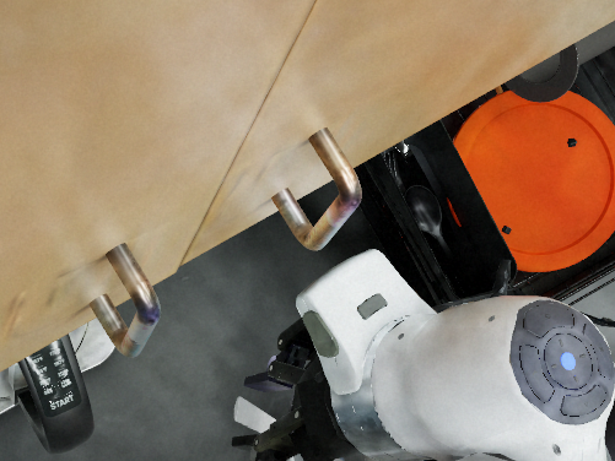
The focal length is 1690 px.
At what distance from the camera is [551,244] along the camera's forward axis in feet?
4.649

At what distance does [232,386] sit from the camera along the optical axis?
1.389m

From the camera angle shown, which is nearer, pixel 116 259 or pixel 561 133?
pixel 116 259

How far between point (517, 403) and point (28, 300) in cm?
30.1

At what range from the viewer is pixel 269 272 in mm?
1420

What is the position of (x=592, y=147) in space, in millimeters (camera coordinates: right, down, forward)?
(239, -70, 1420)

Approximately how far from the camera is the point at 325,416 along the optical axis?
1.068 m

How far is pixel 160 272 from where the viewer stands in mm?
852

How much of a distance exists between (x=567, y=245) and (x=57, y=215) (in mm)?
871

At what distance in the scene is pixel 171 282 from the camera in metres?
1.401

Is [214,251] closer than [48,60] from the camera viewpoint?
No

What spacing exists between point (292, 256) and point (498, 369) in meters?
0.536

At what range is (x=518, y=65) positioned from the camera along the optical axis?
91.8 centimetres

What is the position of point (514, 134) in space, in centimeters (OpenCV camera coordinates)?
(17.3, -8.0, 141.1)

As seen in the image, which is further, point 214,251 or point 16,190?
point 214,251

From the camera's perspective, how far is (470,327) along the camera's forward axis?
93.4 cm

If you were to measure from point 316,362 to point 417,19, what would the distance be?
1.534 feet

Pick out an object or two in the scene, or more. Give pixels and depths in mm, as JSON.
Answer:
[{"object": "black drying rack", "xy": [422, 259], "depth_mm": 1318}, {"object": "spoon", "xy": [431, 209], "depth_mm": 1344}, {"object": "white utensil", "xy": [254, 415], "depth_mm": 1220}]
